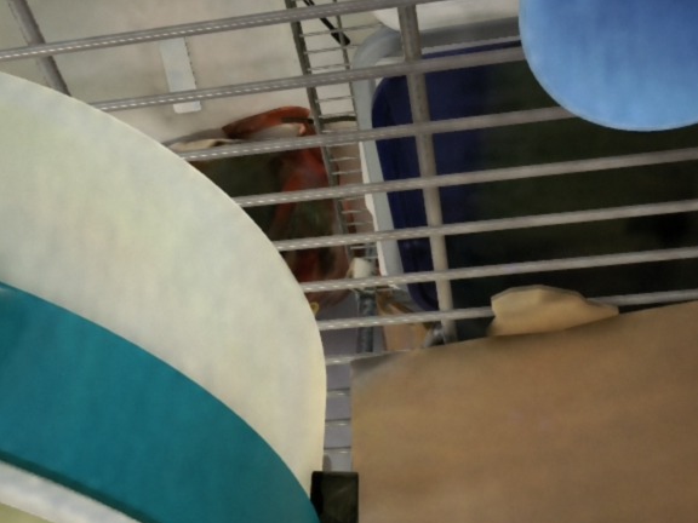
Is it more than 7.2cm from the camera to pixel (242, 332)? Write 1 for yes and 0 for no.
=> 1
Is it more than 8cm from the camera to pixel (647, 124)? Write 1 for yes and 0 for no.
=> 1
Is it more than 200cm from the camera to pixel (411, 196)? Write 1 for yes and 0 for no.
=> 0
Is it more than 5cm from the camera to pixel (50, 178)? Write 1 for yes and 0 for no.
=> 1
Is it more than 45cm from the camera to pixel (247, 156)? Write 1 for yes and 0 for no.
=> 1
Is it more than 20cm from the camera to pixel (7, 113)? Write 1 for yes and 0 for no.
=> 0
